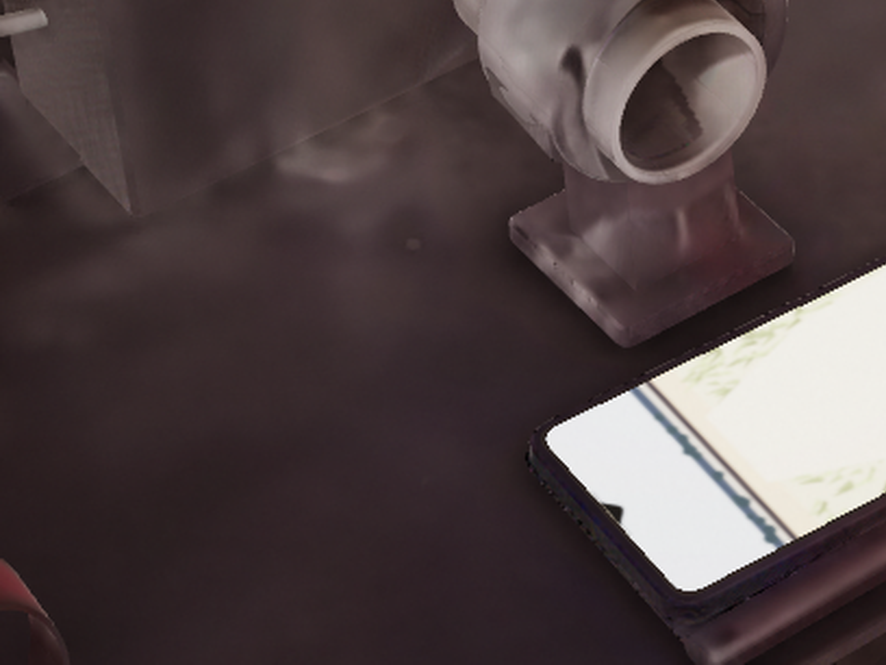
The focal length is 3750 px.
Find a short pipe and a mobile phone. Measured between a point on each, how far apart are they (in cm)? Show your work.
Short pipe: pixel (646, 109), depth ≈ 101.0 cm
Mobile phone: pixel (780, 437), depth ≈ 98.6 cm
Offset across the image ≈ 9.4 cm
Depth offset = 101.0 - 98.6 = 2.4 cm
Distance = √(offset across the image² + depth offset²) = √(9.4² + 2.4²) = 9.7 cm
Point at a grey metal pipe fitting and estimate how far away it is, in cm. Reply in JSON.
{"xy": [611, 216], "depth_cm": 101.9}
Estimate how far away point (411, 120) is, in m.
1.093
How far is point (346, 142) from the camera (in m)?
1.086
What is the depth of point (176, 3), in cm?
102.6
